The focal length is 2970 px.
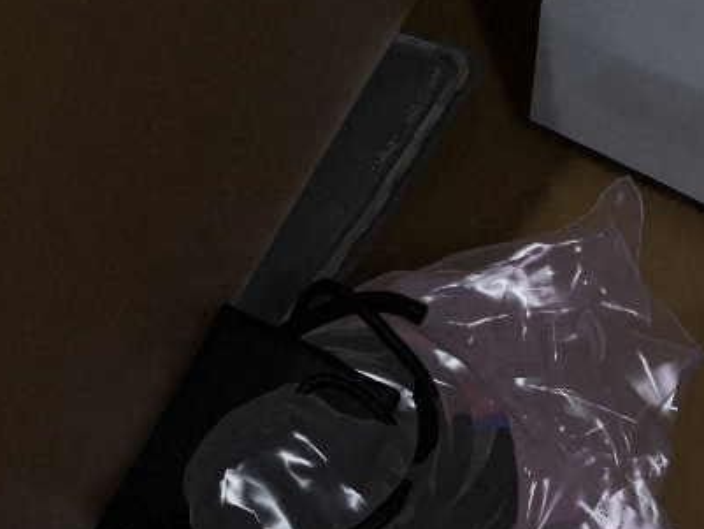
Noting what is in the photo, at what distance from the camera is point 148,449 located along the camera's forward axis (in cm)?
69.9

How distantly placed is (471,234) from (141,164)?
0.549ft

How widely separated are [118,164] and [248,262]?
98mm

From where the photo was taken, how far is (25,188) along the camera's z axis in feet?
1.952

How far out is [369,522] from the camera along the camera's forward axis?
67.1cm

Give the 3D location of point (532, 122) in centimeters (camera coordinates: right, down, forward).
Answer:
(4.9, -3.8, 79.8)

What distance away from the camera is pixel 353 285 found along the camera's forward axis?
77.7 centimetres

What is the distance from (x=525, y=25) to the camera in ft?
2.687

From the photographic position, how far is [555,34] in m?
0.753

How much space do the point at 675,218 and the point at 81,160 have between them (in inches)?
8.50

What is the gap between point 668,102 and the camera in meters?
0.743

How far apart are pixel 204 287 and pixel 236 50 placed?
0.208 feet

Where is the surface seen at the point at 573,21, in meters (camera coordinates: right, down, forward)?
(0.056, -0.061, 0.745)

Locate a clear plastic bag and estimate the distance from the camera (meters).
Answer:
[432,419], 0.686 meters

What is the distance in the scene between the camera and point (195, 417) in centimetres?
70.0
